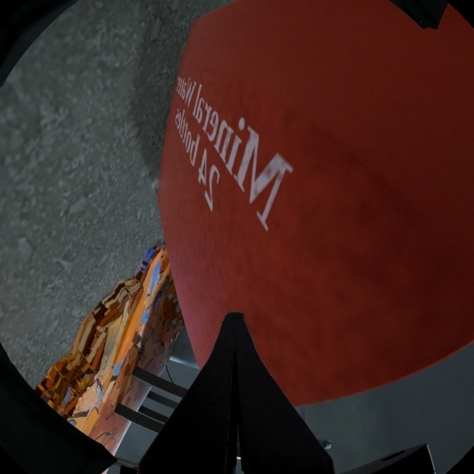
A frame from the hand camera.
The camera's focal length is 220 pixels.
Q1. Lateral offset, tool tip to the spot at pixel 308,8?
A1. right: 2.7cm

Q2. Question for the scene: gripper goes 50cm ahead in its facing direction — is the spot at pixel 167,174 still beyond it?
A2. no

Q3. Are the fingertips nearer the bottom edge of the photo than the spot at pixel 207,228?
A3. yes

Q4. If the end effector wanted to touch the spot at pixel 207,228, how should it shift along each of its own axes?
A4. left: 1.7cm / up: 1.7cm / forward: 5.8cm

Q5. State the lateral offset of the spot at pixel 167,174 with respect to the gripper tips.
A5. left: 8.3cm

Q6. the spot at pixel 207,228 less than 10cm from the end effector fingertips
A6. yes

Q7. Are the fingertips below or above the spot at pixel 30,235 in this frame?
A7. below

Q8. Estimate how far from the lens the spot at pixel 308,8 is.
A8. 4.3cm

